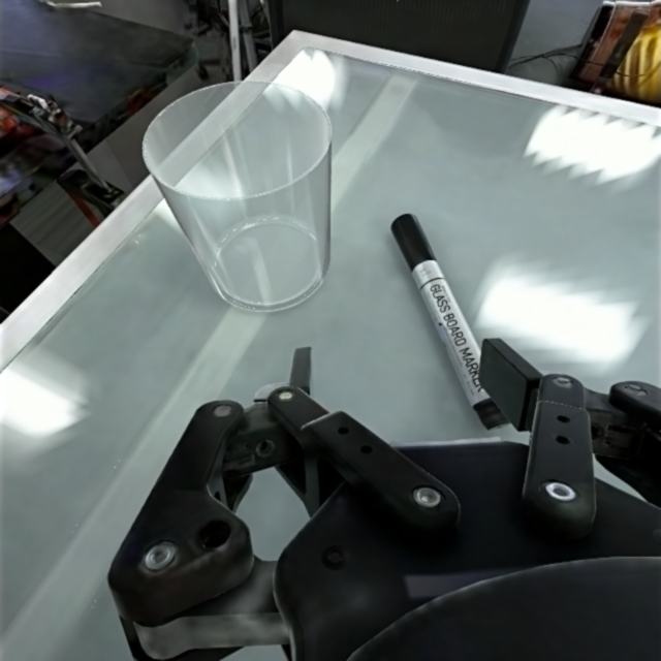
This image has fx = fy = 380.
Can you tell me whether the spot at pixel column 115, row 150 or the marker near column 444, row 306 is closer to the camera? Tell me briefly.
Going with the marker near column 444, row 306.
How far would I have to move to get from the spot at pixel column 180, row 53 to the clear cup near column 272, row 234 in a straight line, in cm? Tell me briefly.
35.9 centimetres or so.
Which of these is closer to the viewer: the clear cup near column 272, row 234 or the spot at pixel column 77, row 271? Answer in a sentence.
It looks like the clear cup near column 272, row 234 is nearer.
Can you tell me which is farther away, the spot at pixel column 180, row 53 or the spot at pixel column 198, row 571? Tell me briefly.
Farther: the spot at pixel column 180, row 53
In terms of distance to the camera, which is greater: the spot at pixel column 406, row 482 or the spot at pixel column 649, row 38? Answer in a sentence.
The spot at pixel column 649, row 38 is more distant.
